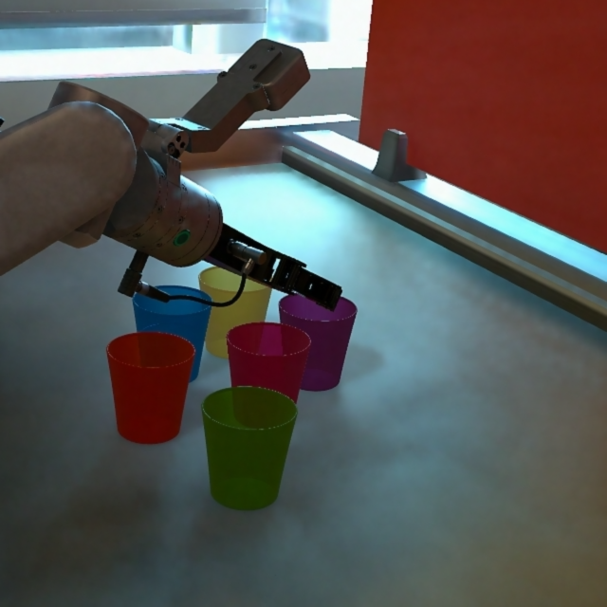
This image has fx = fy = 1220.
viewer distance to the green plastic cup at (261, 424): 102.3 centimetres
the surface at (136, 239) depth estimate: 76.4 centimetres
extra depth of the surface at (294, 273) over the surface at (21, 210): 21.0 centimetres
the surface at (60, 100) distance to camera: 70.6 centimetres
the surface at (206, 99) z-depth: 81.1 centimetres
